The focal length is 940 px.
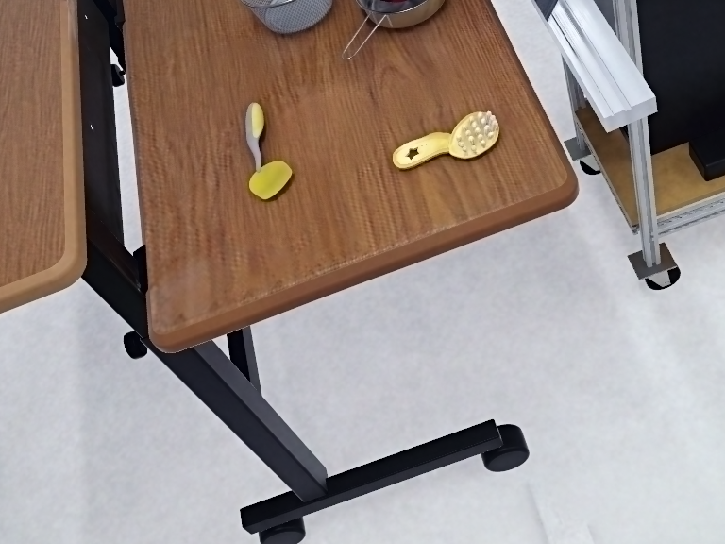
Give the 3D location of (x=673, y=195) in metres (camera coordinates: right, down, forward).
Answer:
(0.445, -0.109, 1.324)

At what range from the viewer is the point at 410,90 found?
0.945 metres

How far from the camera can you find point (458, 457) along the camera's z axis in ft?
4.266

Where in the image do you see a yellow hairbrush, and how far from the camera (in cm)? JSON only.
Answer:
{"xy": [480, 135], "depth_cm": 86.0}

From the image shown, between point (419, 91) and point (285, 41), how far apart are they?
0.195m

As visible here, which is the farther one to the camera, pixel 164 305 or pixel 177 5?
pixel 177 5

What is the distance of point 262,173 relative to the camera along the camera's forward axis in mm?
940

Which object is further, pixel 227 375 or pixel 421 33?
pixel 227 375

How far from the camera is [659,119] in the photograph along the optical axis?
1313mm

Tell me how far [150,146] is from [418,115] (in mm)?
300

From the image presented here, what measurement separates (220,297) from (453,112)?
11.25 inches

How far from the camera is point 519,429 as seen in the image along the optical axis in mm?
1338

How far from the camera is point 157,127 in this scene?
3.387ft

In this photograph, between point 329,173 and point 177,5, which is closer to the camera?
point 329,173

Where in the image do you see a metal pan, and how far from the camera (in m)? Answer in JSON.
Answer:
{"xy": [422, 11], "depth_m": 0.981}

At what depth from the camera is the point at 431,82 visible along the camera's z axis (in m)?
0.941

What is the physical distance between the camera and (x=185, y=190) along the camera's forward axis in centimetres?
96.4

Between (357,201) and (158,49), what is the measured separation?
0.380m

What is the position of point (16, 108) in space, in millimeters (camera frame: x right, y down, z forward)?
(-328, -155, 902)
